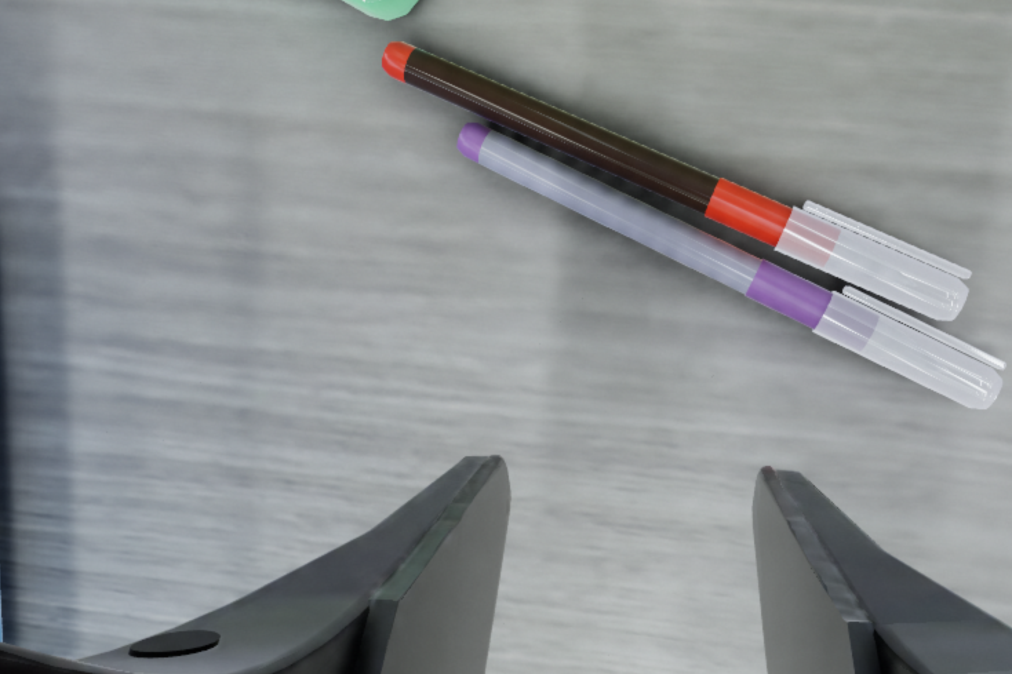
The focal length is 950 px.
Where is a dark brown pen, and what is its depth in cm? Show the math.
Position in the image: (605, 150)
Edge pixels: (383, 53), (784, 228)
Apparent size = sqrt((784 - 383)^2 + (228 - 53)^2) = 438 px
True size ≈ 10.0 cm
Distance from the camera = focal length * true size / apparent size = 950 * 10.0 / 438 = 21.7 cm
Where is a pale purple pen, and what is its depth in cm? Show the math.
Position in the image: (717, 259)
Edge pixels: (459, 135), (824, 311)
Apparent size = sqrt((824 - 459)^2 + (311 - 135)^2) = 405 px
True size ≈ 9.4 cm
Distance from the camera = focal length * true size / apparent size = 950 * 9.4 / 405 = 22.0 cm
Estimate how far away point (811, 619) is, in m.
0.104
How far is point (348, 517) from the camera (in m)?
0.251
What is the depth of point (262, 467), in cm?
25.1
